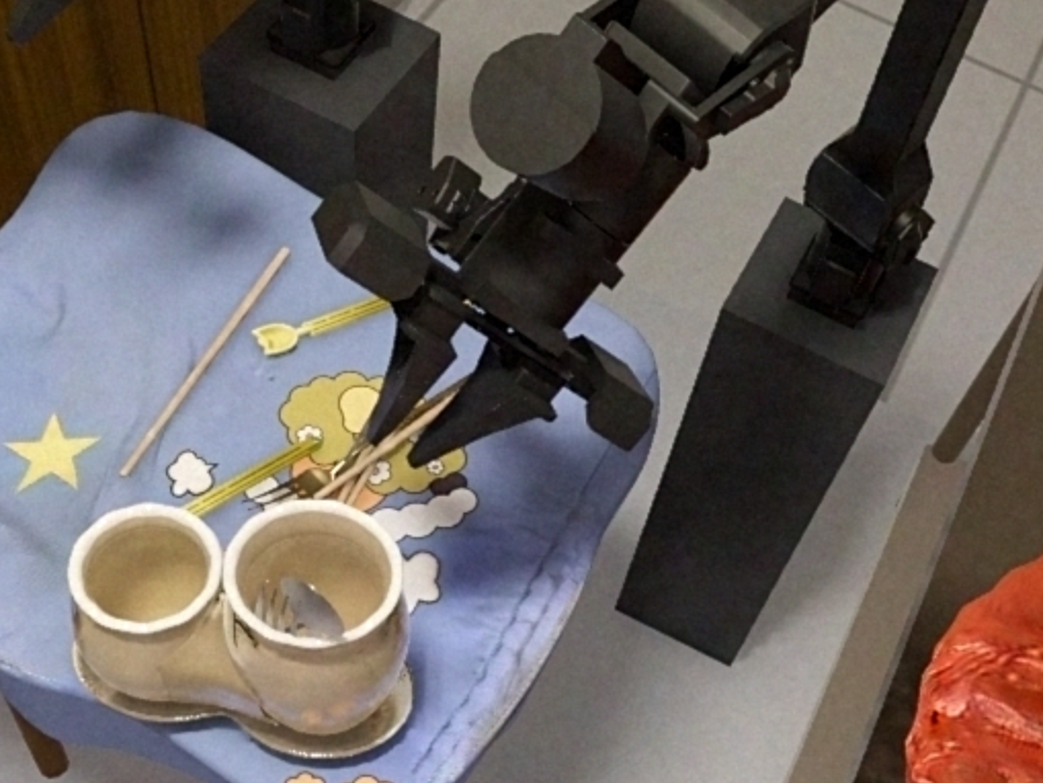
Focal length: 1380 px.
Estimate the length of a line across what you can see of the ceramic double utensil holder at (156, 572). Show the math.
Actual size ≈ 17.6 cm
Edge pixels: (70, 616), (409, 616)
Size in pixels = 409 − 70 = 339 px
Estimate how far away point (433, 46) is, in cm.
115.6
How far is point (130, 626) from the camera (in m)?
0.702
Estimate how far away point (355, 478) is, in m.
0.910
